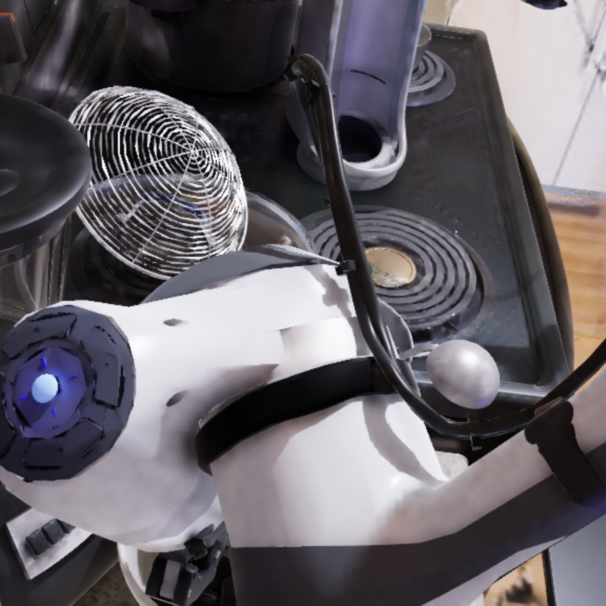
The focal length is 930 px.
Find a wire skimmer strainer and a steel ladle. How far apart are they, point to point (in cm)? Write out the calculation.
Wire skimmer strainer: pixel (115, 91), depth: about 66.8 cm
Steel ladle: pixel (469, 362), depth: about 66.8 cm
Offset across the image: about 32.0 cm
Depth offset = 66.8 - 66.8 = 0.0 cm
Straight-line distance = sqrt(offset across the image^2 + depth offset^2) = sqrt(32.0^2 + 0.0^2) = 32.0 cm
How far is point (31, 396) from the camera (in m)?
0.356
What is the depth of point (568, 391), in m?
0.358
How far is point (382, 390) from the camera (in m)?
0.372
